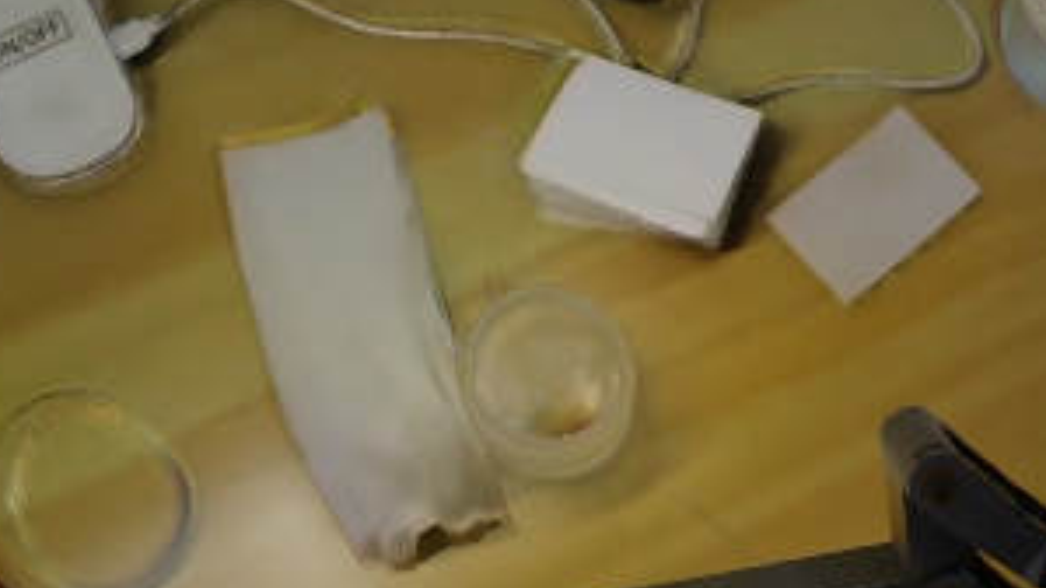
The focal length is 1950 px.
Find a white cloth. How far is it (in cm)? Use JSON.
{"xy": [341, 337], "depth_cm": 60.0}
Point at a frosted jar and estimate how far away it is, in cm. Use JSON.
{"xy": [550, 421], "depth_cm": 57.3}
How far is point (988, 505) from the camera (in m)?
0.302
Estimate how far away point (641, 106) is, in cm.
61.4
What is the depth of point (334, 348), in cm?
59.9
